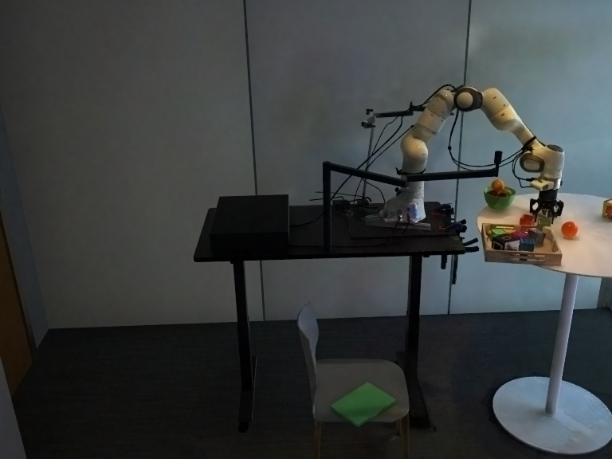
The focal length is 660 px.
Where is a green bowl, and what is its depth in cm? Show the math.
Pixel: (500, 201)
Endpoints: (484, 198), (513, 198)
Size in pixels = 513 - 484 = 29 px
Physical size ~ 13.8 cm
Distance = focal length * physical size / size in pixels = 660 * 13.8 / 29 = 314.1 cm
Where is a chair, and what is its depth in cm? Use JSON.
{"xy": [332, 374], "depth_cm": 310.6}
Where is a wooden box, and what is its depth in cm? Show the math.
Pixel: (551, 249)
Endpoints: (482, 242), (559, 246)
Size in pixels = sqrt((559 - 482)**2 + (246 - 242)**2) = 77 px
Physical size ~ 31.0 cm
Distance = focal length * physical size / size in pixels = 660 * 31.0 / 77 = 265.7 cm
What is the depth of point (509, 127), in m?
2.888
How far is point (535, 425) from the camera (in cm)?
335.5
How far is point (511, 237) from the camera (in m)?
2.749
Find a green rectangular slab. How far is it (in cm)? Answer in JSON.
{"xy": [362, 407], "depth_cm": 286.3}
